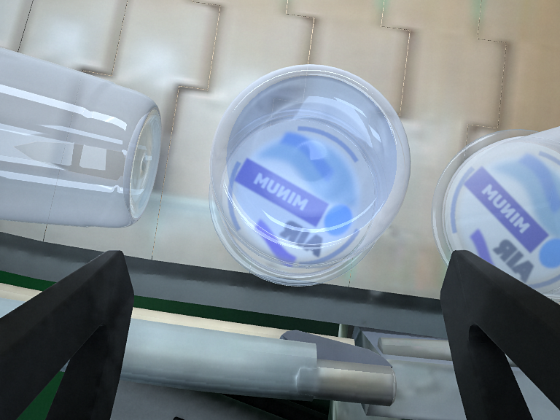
Input: Can you tell if the curved guide rail at (267, 365) is more than 5.3 cm away from the camera?
A) No
B) Yes
Output: B
Input: Measure how far point (547, 44) and the curved guide rail at (267, 365) are from each other.
A) 8.2 cm
B) 64.2 cm
C) 16.3 cm
D) 32.4 cm
Output: C
Input: What depth does the camera see point (94, 301) at?
A) 4.0 cm
B) 7.7 cm
Output: B
Input: How far does point (167, 73) lie from the point of view of this shot?
A) 29.9 cm
B) 17.7 cm
C) 10.4 cm
Output: B
Input: Please tell me the depth of point (291, 34) as seen from the camera.
A) 6.8 cm
B) 17.8 cm
C) 11.0 cm
Output: B
